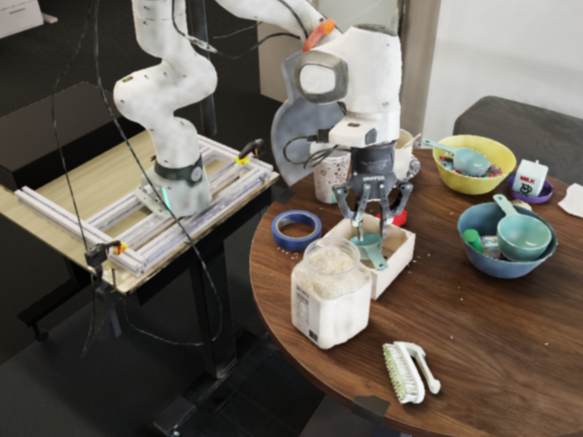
Measured from the camera, the spot at column 43, row 391 is 2.07 m away.
The z-distance from the camera to the spot at column 314, row 261 is 0.91 m.
From the lens, the teal measuring cup at column 520, row 235 is about 1.09 m away.
When the yellow bowl at column 455, row 182 and the spot at column 163, row 308 are compared by distance to the camera, the closer is the yellow bowl at column 455, row 182.
The estimated distance from the purple jar lid at column 547, row 189 to the yellow bowl at column 455, row 182 is 0.21 m.
